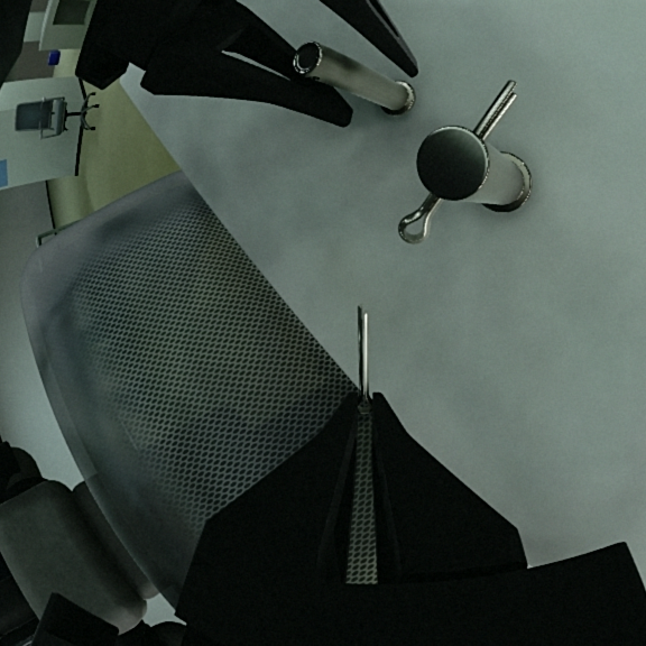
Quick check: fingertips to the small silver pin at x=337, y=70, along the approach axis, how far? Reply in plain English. The approach-axis offset between the TCP and the small silver pin at x=337, y=70 is 2.8 centimetres.
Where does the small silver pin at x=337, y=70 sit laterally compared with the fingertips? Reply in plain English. The arm's lateral step to align the jaws with the small silver pin at x=337, y=70 is 1.0 centimetres left.
